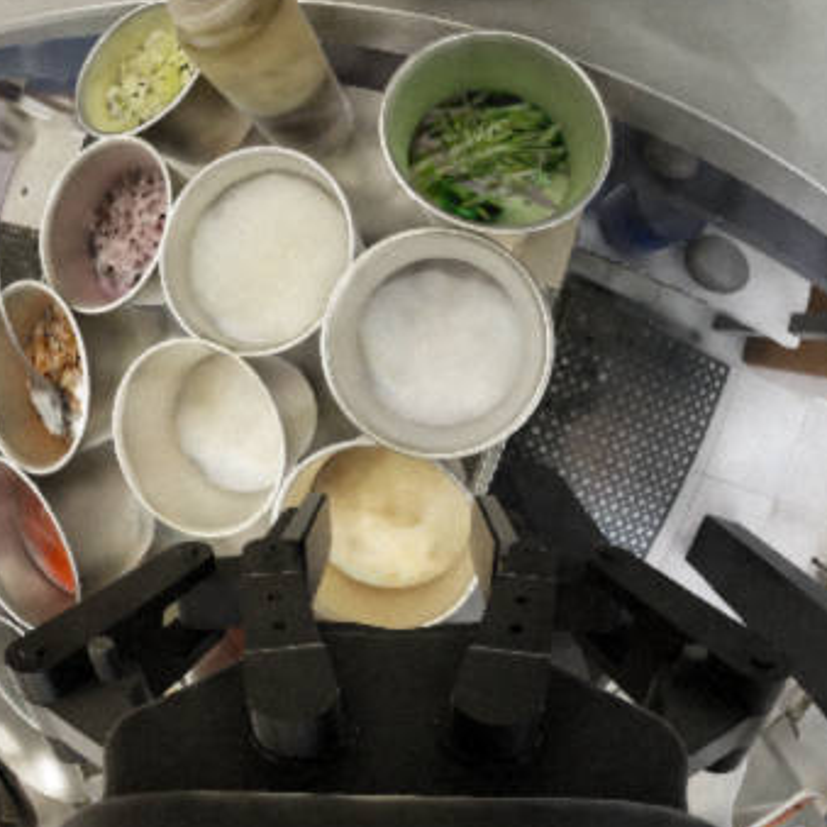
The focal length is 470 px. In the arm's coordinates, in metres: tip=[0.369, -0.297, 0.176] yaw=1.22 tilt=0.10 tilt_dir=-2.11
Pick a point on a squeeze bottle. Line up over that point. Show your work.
Squeeze bottle: pixel (247, 15)
Going straight down, the gripper lands at: (420, 450)
Offset right in the image ≈ -0.078 m
Offset up in the image ≈ 0.217 m
Image right, in the arm's axes = (cos(yaw), sin(yaw)) = (cos(1.22), sin(1.22)) = (0.344, 0.939)
Image up, in the arm's axes = (-sin(yaw), cos(yaw)) = (-0.939, 0.344)
Move = offset right × image right + offset up × image up = -0.078 × (0.344, 0.939) + 0.217 × (-0.939, 0.344) = (-0.231, 0.001) m
Target = tip + move = (0.369, -0.297) + (-0.231, 0.001) = (0.138, -0.296) m
Length of the move = √((-0.231)² + 0.001²) = 0.231 m
Already lined up (within 0.02 m)? 0.231 ≥ 0.02, so no
